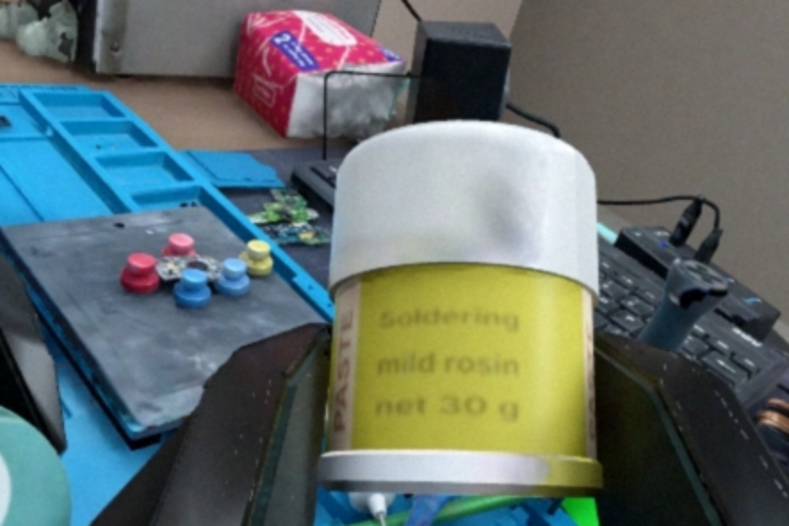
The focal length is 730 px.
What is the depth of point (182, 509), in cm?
5.5
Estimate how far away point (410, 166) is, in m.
0.082
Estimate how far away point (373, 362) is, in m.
0.079
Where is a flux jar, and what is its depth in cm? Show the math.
Location: (403, 357)
Opposite edges: (329, 376), (594, 383)
Apparent size = √((594 − 329)² + (383 − 376)²) = 265 px
Physical size ≈ 3.0 cm
Distance from the camera = focal length × physical size ÷ apparent size = 730 × 3.0 ÷ 265 = 8.3 cm
